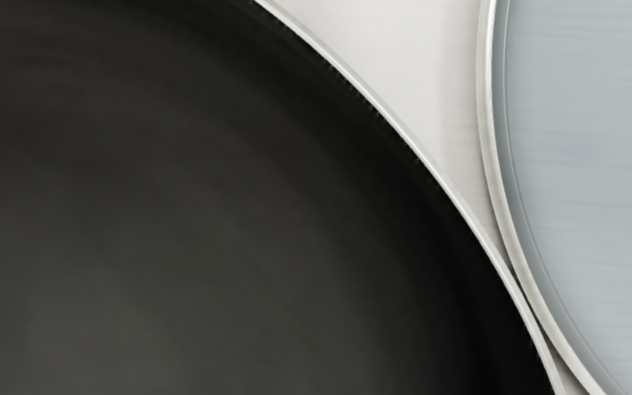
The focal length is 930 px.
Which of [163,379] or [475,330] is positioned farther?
[163,379]

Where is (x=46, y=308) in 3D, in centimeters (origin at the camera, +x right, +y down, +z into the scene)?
(-6.8, 2.8, 23.3)

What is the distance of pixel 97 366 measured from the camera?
23.4 cm

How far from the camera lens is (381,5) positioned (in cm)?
22.5

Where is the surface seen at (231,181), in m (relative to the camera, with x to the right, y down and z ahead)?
(-0.021, -0.004, 0.228)

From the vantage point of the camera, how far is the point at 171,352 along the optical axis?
0.766ft

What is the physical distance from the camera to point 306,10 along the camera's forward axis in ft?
0.741

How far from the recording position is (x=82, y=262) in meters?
0.231

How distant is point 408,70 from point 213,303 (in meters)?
0.075

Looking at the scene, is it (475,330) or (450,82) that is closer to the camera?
(475,330)

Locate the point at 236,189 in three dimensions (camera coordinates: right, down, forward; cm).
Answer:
(-1.9, -0.2, 22.8)

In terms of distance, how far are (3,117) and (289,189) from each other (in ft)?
0.237

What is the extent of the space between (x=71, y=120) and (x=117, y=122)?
0.038 ft

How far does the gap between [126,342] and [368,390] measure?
0.204 ft

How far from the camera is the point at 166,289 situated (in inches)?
9.12

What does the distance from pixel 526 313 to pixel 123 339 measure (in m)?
0.134

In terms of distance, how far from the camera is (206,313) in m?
0.232

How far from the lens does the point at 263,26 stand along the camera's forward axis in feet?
0.606

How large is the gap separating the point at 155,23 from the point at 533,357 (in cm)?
12.3

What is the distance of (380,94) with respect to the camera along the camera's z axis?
0.748 ft

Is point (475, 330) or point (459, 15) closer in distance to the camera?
point (475, 330)
